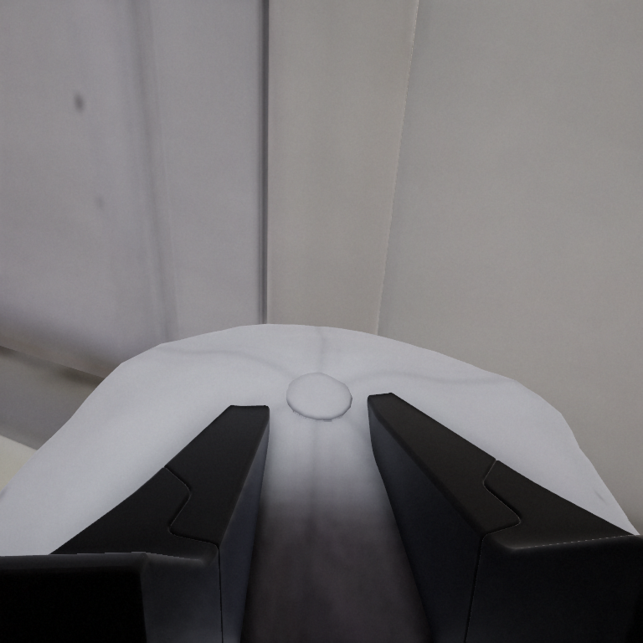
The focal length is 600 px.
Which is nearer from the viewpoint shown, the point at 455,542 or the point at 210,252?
the point at 455,542

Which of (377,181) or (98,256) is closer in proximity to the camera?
(377,181)

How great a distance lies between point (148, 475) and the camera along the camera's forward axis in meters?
0.093

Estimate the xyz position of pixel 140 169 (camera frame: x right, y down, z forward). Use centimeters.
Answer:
(-10.2, -8.6, 34.2)

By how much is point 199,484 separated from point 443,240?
0.232 meters

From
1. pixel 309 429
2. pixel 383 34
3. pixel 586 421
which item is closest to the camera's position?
pixel 309 429

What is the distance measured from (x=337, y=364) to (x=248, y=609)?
0.044 m

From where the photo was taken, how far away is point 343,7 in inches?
9.84

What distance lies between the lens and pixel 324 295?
0.323 m

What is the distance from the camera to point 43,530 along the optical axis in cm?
9.3

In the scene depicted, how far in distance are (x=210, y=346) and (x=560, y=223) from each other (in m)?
0.195

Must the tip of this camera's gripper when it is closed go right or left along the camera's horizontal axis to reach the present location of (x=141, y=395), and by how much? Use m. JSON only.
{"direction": "left", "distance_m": 0.028}

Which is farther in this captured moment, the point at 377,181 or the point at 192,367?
the point at 377,181

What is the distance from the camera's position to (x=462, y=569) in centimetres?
6.6

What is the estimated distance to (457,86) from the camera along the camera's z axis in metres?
0.249

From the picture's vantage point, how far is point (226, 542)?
0.063 metres

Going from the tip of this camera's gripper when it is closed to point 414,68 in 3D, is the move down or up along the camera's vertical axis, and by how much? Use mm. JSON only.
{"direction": "up", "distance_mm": 123}

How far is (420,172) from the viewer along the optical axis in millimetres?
272

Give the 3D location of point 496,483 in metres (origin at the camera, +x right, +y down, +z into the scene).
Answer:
(0.021, 0.019, 0.072)

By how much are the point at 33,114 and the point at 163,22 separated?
0.111 metres

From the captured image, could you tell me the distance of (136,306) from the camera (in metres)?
0.393

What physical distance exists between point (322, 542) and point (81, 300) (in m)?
0.363

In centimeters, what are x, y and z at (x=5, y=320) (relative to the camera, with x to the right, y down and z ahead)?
(-23.7, -0.1, 45.4)

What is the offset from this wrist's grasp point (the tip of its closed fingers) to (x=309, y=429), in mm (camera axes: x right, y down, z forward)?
(1, 0, -15)

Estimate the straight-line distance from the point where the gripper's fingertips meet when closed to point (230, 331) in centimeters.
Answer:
2.6

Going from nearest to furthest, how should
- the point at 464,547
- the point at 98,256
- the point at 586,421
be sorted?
1. the point at 464,547
2. the point at 586,421
3. the point at 98,256
